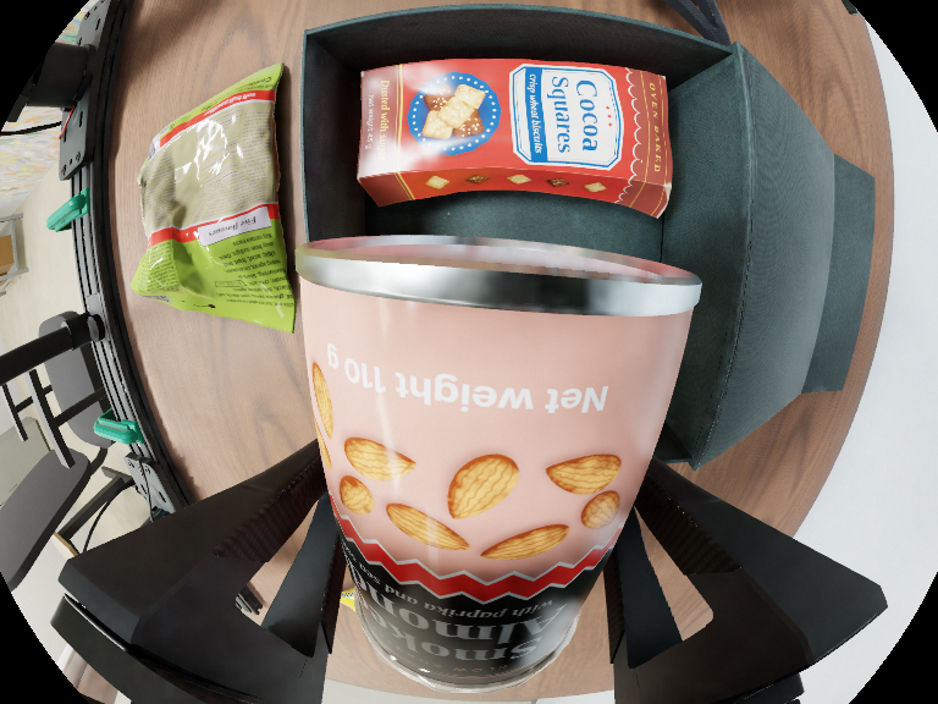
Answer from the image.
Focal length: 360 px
Estimate the vertical offset, in the gripper's own frame, from the end-effector axis to the green snack bag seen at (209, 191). [cm] Answer in JSON. Positive means up.
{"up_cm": 7.3}
Please say if the green snack bag is on the left or right of the tool. Answer in JSON.
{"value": "left"}
In the approach direction, what's the distance between the fingertips and the green snack bag? [cm] Answer in JSON.
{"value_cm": 11.8}
